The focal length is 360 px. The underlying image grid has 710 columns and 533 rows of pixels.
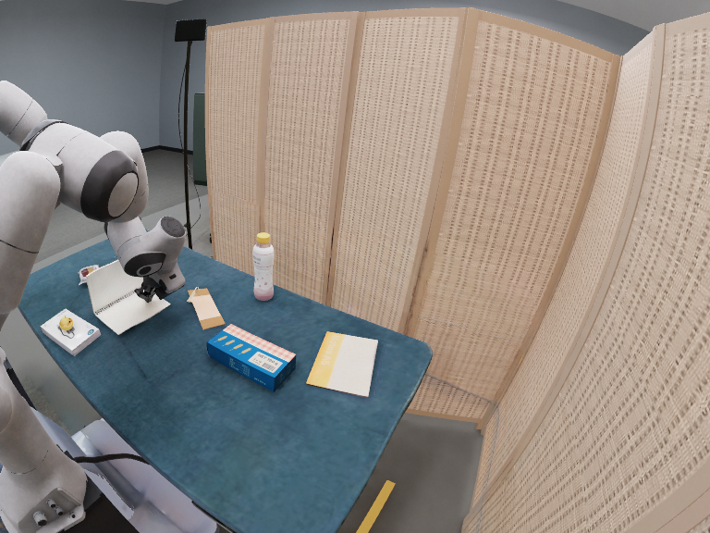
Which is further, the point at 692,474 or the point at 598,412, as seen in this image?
the point at 598,412

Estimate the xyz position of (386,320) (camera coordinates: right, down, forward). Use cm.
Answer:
(13.3, 22.6, 148.1)

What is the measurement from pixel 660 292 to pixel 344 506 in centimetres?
68.5

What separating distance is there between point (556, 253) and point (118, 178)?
50.50 inches

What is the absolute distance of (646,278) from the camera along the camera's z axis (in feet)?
1.702

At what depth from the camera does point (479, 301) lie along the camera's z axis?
1300 millimetres

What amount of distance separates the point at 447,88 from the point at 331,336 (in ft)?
2.732

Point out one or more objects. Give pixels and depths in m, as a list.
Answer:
- white usb hub box [78, 336]: 0.769 m
- drink bottle [263, 259]: 1.022 m
- black panel stand [187, 27]: 1.310 m

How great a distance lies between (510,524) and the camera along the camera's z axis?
0.745 metres

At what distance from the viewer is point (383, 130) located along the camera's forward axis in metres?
1.253

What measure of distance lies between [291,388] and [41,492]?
59.8 cm

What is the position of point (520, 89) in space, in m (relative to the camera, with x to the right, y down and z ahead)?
(0.508, -0.546, 0.932)

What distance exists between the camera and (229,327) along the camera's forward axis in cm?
88.8

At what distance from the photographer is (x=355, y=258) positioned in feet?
5.061

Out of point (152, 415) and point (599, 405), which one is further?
point (152, 415)

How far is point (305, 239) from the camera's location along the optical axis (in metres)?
1.735

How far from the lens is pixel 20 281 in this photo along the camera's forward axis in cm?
30.6

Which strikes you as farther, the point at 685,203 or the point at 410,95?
the point at 410,95
